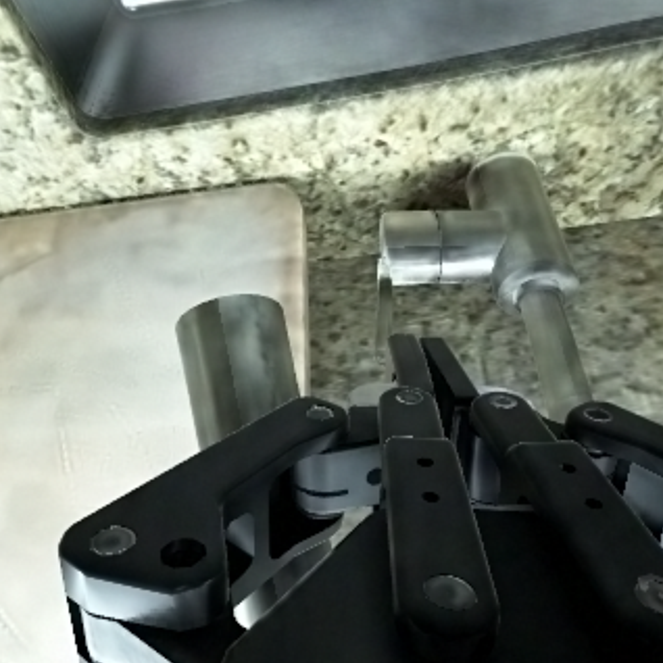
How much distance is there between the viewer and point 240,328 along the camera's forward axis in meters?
0.156

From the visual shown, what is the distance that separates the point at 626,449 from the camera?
4.56 inches

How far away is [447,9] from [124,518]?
1.327 feet

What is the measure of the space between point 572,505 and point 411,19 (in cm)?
38.7

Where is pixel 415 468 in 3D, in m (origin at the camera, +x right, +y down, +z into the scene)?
(0.013, 0.021, 0.096)

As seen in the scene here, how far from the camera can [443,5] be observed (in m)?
0.409

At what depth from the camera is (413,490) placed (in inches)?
3.55

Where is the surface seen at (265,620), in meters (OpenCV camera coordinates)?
(-0.008, 0.036, 0.076)

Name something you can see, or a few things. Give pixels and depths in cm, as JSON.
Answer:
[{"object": "faucet lever handle", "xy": [418, 238], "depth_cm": 35.7}]

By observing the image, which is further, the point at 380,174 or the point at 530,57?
the point at 380,174

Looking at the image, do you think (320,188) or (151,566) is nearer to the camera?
(151,566)

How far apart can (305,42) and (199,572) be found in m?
0.399

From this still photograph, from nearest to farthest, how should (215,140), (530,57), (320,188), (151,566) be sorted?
1. (151,566)
2. (530,57)
3. (215,140)
4. (320,188)

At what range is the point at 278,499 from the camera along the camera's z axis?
0.407ft

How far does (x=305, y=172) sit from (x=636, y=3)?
0.214m

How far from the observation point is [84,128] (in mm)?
382

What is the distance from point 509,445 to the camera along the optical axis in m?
0.112

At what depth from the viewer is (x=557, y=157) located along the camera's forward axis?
400 mm
